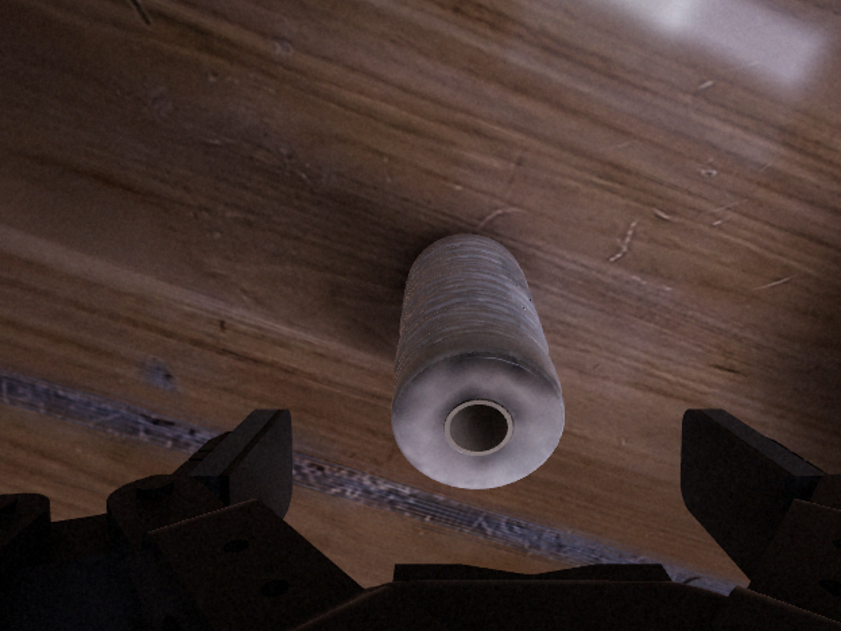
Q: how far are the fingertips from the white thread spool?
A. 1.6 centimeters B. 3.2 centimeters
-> B
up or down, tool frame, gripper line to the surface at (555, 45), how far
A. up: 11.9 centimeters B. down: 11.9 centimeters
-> A
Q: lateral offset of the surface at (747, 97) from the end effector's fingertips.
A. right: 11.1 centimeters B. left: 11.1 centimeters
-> A
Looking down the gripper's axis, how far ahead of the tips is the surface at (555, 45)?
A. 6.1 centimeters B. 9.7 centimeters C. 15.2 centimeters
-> B
